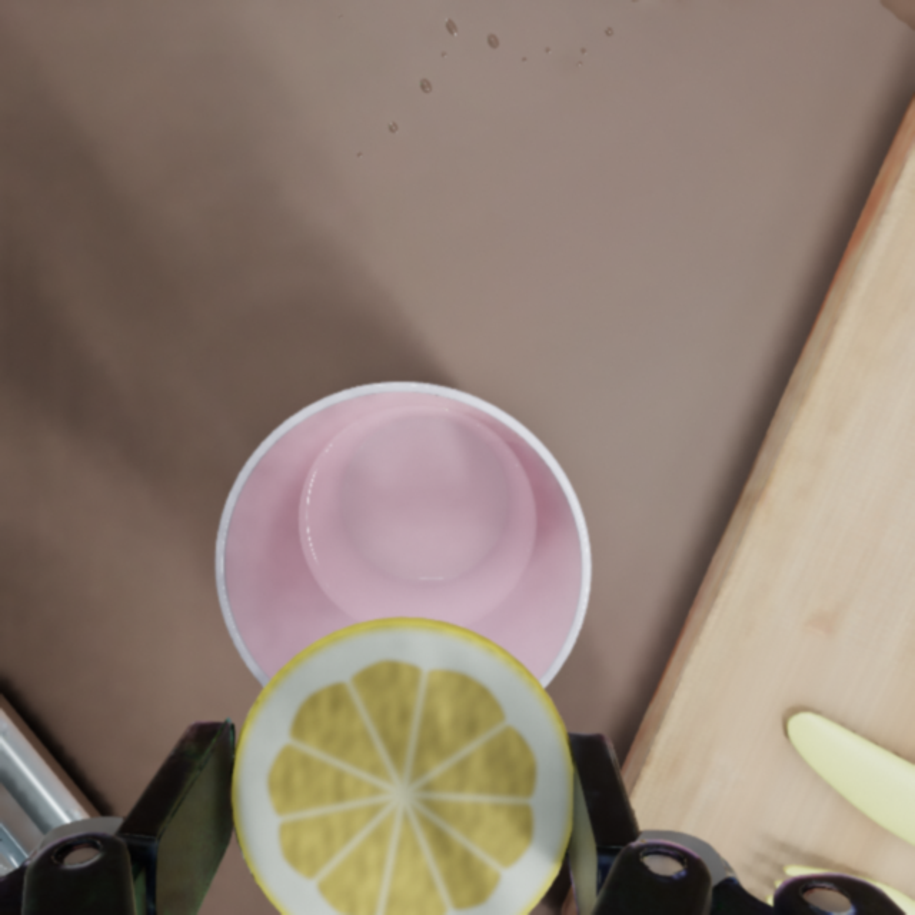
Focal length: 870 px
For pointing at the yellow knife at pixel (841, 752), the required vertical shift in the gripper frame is down.
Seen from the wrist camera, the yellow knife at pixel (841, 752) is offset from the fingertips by 12 cm to the right.
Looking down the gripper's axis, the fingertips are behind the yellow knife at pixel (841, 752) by 8 cm.
